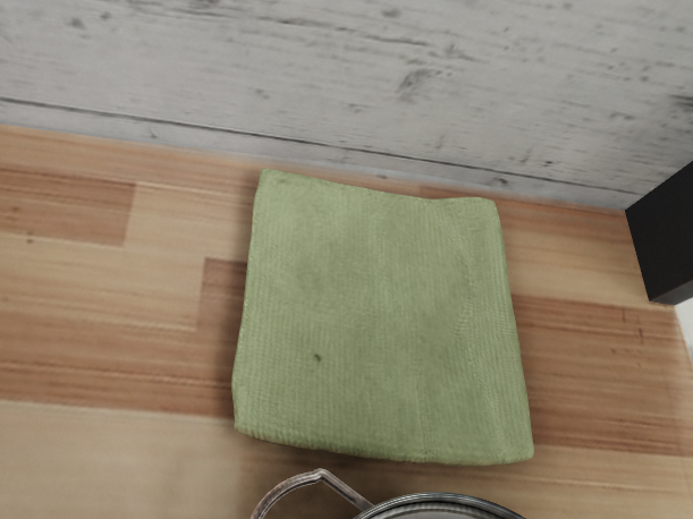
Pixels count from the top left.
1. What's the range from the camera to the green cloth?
approximately 197 millimeters
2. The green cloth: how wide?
approximately 104 millimeters
